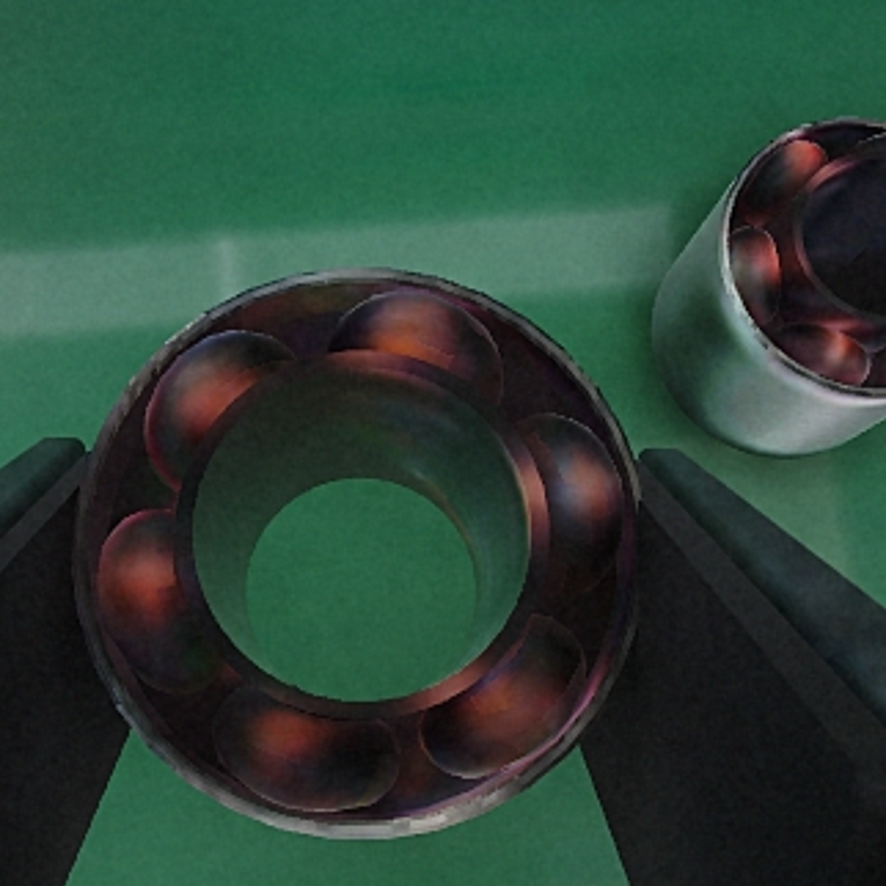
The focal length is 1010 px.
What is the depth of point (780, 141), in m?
0.154
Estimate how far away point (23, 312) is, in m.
0.179
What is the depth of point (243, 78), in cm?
18.9
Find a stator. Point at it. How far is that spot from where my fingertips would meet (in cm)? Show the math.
Where the fingertips would meet: at (358, 598), depth ≈ 9.6 cm
Stator: at (565, 548), depth ≈ 7.8 cm
Forward = object depth - fingertip depth = 7.8 - 9.6 = -1.8 cm
Right of the fingertips ≈ 1.6 cm
Down from the fingertips ≈ -0.4 cm
Straight-line distance = √(forward² + right² + down²) = √((-1.8)² + 1.6² + (-0.4)²) = 2.4 cm
